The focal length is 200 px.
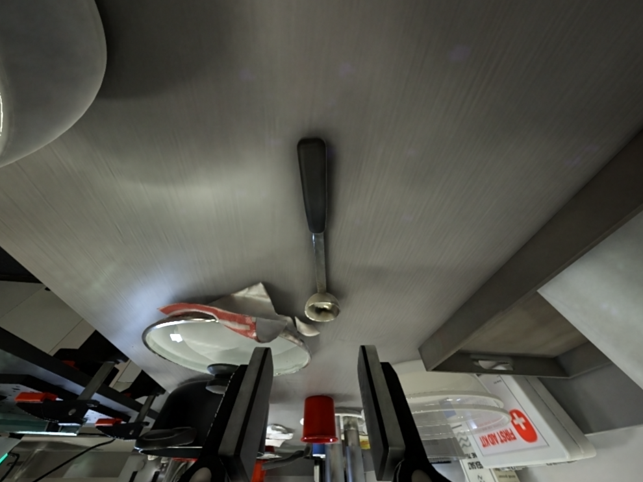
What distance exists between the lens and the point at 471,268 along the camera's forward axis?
22.0 cm

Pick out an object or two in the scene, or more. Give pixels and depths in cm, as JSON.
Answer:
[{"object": "red cup", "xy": [323, 431], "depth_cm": 45.0}, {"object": "clear plastic bowl", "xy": [472, 421], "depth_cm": 41.6}, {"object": "scoop", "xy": [306, 150], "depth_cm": 12.6}, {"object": "red striped towel", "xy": [258, 325], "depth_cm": 21.9}, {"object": "gray tray", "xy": [513, 317], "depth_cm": 27.6}]

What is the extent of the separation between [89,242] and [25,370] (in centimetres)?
27.3

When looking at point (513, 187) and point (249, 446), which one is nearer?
point (249, 446)

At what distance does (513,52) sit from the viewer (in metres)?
0.112

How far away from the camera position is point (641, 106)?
5.09 inches

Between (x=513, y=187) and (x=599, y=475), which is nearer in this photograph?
(x=513, y=187)

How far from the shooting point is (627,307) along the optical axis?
142 millimetres

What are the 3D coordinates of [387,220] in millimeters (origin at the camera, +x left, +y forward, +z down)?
(-59, 179, -19)

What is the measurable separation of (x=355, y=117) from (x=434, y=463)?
0.786 meters

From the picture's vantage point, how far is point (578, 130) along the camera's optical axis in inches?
5.38

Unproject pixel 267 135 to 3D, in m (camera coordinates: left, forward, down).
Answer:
(0.038, 0.134, -0.073)

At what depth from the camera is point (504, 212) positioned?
176 mm

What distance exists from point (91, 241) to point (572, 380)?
71.2cm

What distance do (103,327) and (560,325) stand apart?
2.210 ft

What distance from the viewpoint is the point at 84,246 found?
191mm

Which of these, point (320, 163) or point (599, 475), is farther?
point (599, 475)

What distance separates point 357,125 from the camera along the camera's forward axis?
13.2cm
